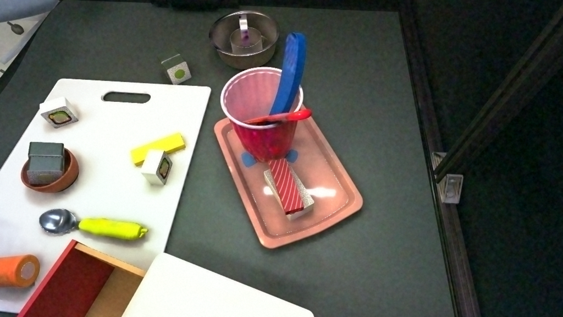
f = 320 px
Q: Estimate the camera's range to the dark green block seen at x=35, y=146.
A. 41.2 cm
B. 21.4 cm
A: A
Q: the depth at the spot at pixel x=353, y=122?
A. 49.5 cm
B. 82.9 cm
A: A
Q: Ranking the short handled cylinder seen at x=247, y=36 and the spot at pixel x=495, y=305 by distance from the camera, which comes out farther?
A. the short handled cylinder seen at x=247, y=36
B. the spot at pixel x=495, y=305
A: A
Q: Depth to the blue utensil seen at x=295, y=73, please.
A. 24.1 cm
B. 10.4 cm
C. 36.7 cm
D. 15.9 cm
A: C
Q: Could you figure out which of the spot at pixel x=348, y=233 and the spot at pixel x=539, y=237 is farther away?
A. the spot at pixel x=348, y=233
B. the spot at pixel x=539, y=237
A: A
